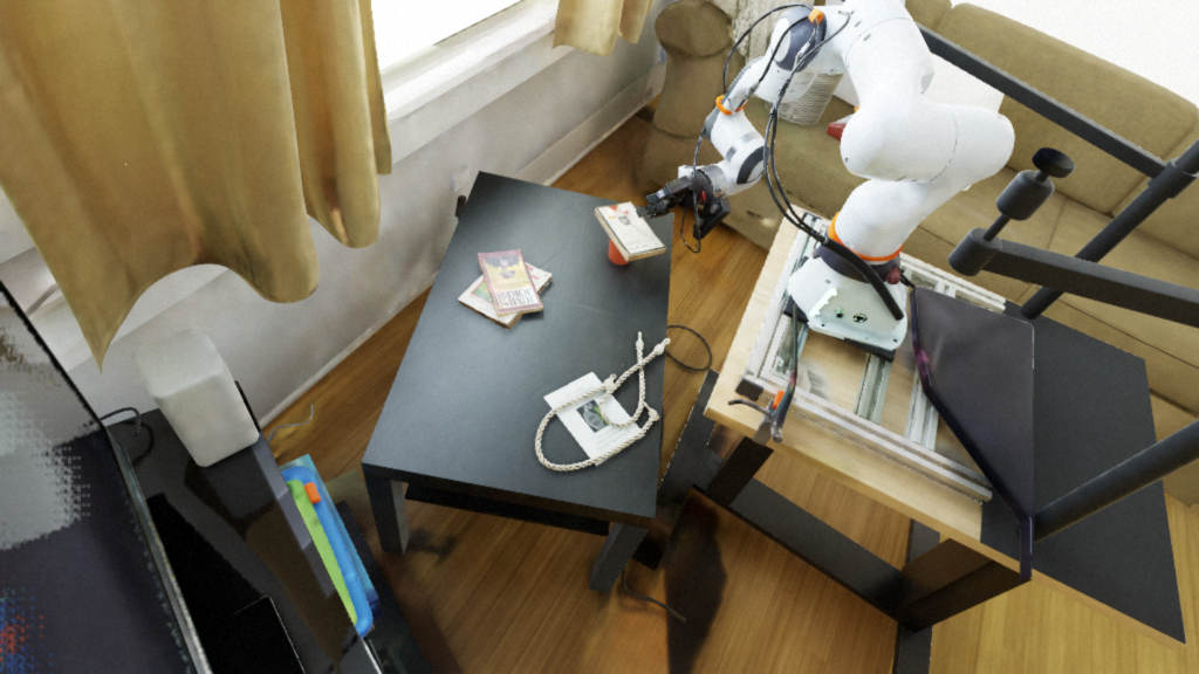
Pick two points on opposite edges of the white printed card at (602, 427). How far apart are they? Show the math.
Real size ≈ 12.2 cm
Endpoints: (581, 400), (616, 445)
Apparent size = sqrt((616 - 581)^2 + (445 - 400)^2) = 57 px
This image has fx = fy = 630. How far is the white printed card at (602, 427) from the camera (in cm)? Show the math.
Depth = focal length * real size / apparent size = 630 * 12.2 / 57 = 134.8 cm
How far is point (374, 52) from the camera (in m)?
1.040
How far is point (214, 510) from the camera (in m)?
0.950
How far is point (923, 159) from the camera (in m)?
0.857
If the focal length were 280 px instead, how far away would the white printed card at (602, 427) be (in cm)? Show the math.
Depth = focal length * real size / apparent size = 280 * 12.2 / 57 = 59.9 cm
